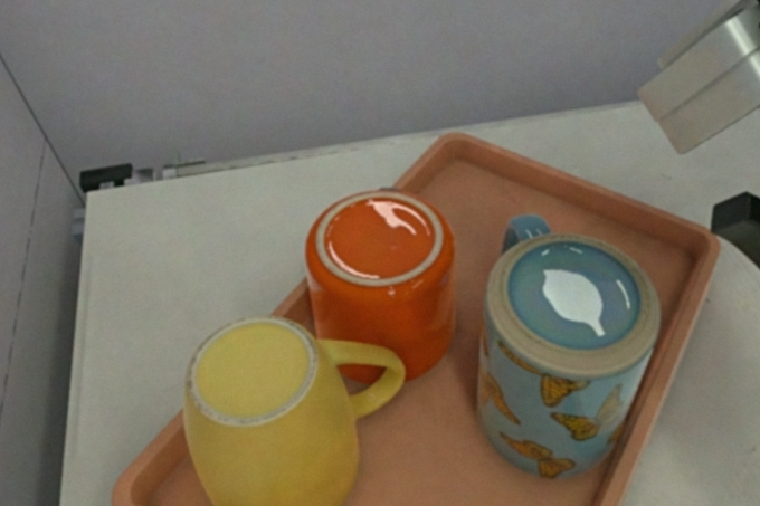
Looking at the picture, what's the actual width of the blue mug at (x=595, y=303)? Reply in plain English.
Answer: 8.0 centimeters wide.
Measure the blue mug at (x=595, y=303) for me, longest side. Reply in plain English.
Answer: Looks like 13.6 centimeters.
What's the depth of the blue mug at (x=595, y=303) in this frame? Reply in plain English.
Answer: Looks like 33.4 centimeters.
Estimate depth: the yellow mug at (x=279, y=422). Reply in plain English.
Answer: Approximately 29.6 centimeters.
